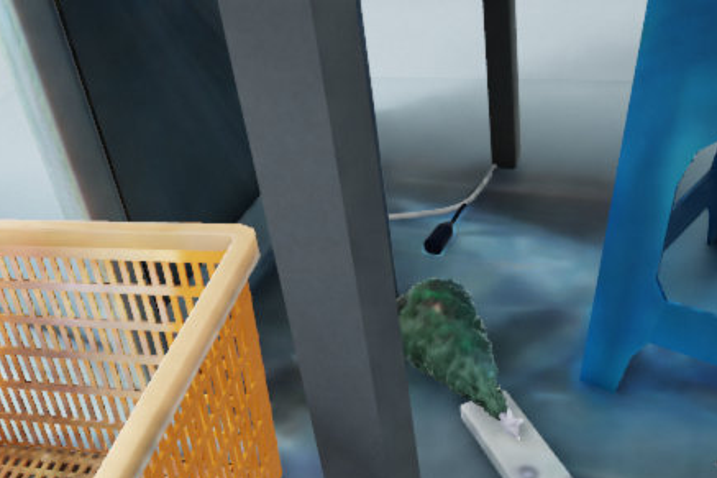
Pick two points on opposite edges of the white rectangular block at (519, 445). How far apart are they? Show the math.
Actual span: about 5.3 cm
Edge pixels: (492, 464), (538, 433)
Apparent span = sqrt((538 - 492)^2 + (464 - 433)^2) = 55 px
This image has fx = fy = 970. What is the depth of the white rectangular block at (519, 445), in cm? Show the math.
Distance from the camera = focal length * actual span / apparent span = 970 * 5.3 / 55 = 93.5 cm
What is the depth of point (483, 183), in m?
1.324
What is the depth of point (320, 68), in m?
0.528
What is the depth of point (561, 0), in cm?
175.9
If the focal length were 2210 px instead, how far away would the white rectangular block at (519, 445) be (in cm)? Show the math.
Distance from the camera = focal length * actual span / apparent span = 2210 * 5.3 / 55 = 213.0 cm
